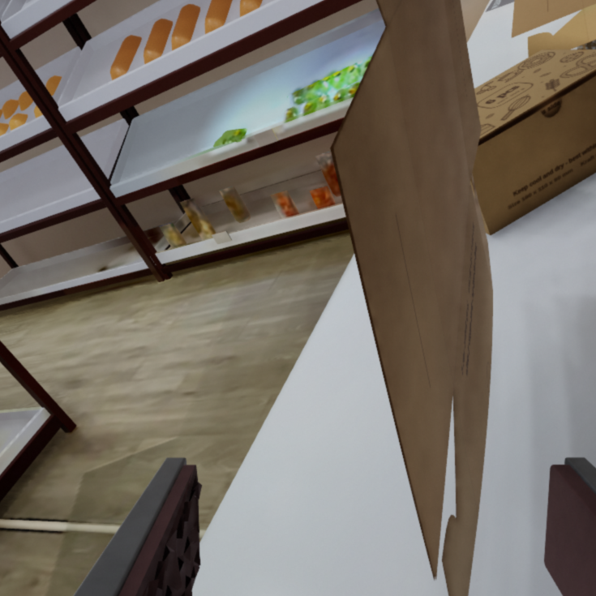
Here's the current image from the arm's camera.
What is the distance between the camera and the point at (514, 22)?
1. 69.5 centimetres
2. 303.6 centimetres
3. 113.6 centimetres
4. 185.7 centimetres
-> 1. 69.5 centimetres
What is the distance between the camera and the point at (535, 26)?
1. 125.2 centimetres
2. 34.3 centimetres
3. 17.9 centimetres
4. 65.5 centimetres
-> 4. 65.5 centimetres
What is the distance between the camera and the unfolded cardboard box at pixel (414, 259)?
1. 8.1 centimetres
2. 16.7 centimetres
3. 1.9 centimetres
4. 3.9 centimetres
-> 2. 16.7 centimetres
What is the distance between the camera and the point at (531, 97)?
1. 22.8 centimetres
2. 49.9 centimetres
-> 2. 49.9 centimetres
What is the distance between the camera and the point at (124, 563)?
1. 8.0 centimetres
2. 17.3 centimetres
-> 1. 8.0 centimetres
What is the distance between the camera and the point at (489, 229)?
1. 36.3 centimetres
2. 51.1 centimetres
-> 2. 51.1 centimetres
